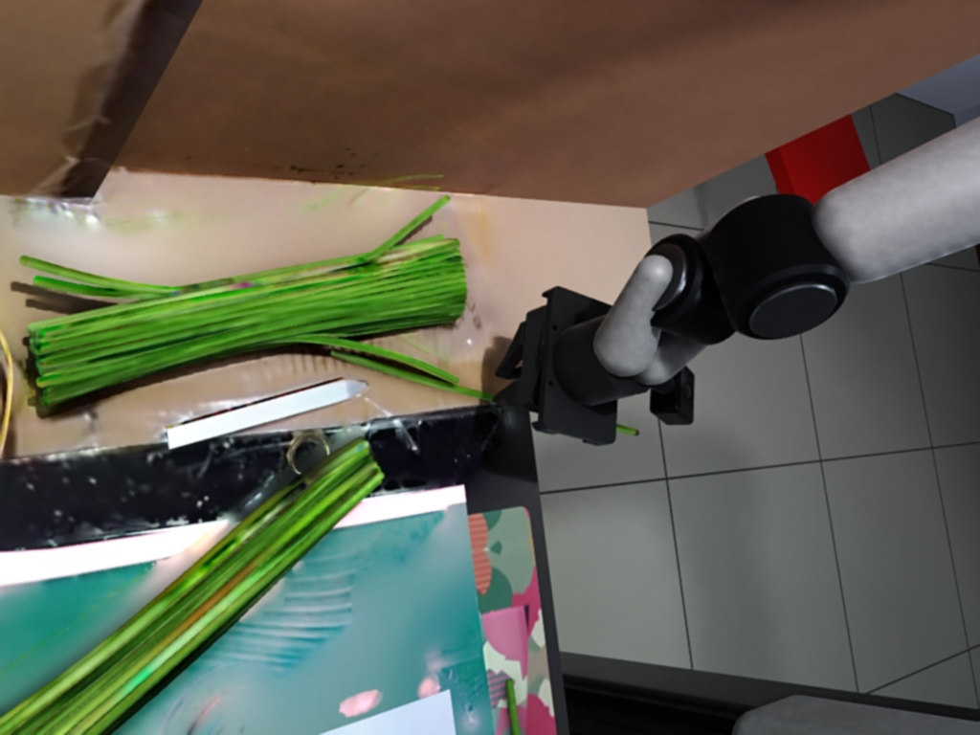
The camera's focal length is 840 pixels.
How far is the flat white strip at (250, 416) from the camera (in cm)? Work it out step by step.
Actual span ~ 14.2 cm
Opposite edges: (167, 440), (362, 384)
Span in pixels = sqrt((362 - 167)**2 + (440 - 384)**2) = 203 px
Distance = focal length * actual span / span in pixels = 840 * 14.2 / 203 = 58.8 cm
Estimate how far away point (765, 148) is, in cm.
71.5
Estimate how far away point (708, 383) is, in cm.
200.4
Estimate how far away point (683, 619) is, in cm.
181.4
